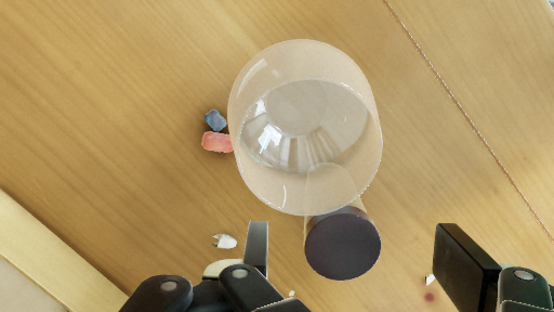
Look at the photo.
[request] Quick check: how far is the red jelly sweet seen at (x=219, y=142) from the clear stemless glass seen at (x=317, y=151)?
(A) 69mm
(B) 101mm
(C) 32mm
(D) 47mm
[reply] (A) 69mm
[request] If you measured straight from the small white fragment seen at (x=226, y=244) to the blue jelly sweet seen at (x=212, y=115) with a ruler, what would you get?
(A) 232mm
(B) 106mm
[reply] (B) 106mm
[request] What's the actual width across the clear stemless glass seen at (x=317, y=151)?
(A) 20mm
(B) 11mm
(C) 36mm
(D) 67mm
[reply] (D) 67mm
[request] What is the longest measurement of the clear stemless glass seen at (x=317, y=151)?
(A) 58mm
(B) 98mm
[reply] (B) 98mm
